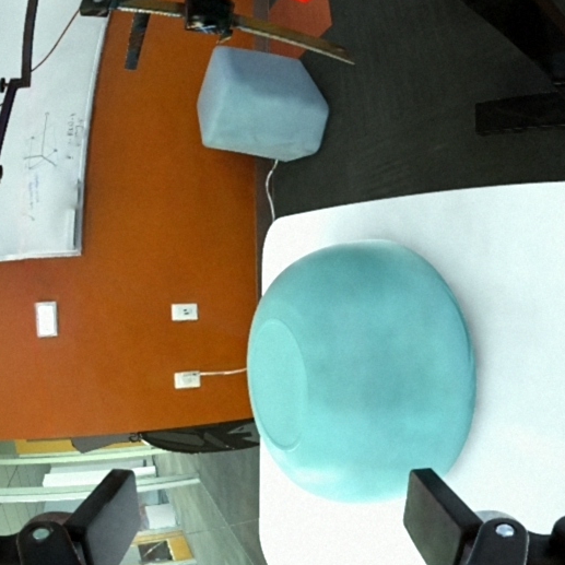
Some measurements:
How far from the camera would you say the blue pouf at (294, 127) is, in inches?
53.2

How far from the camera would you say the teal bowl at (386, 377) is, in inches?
5.9

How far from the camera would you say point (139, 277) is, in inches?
60.9

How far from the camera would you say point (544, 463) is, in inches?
4.7

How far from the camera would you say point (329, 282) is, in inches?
7.1

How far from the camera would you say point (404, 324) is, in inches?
6.2

